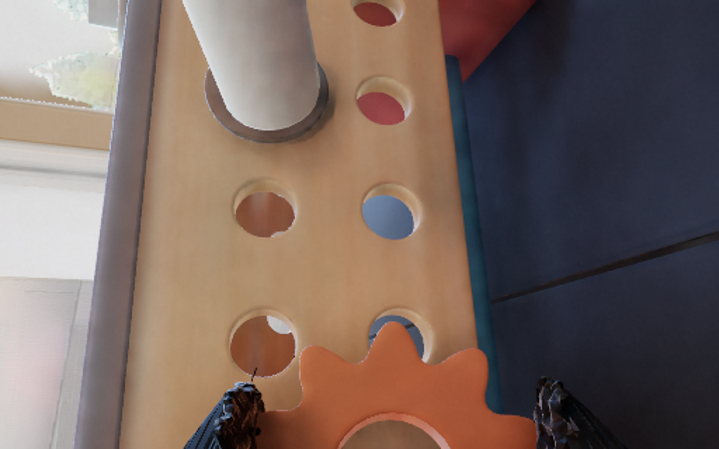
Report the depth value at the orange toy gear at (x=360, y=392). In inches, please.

4.1 inches

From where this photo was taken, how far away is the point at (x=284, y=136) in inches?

6.1 inches

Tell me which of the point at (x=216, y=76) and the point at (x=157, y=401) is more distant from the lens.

the point at (x=157, y=401)

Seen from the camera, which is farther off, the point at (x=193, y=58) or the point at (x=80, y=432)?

the point at (x=193, y=58)

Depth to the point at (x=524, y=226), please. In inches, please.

9.3 inches

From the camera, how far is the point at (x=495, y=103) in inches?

10.5 inches

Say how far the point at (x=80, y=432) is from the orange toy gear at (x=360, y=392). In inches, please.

2.6 inches

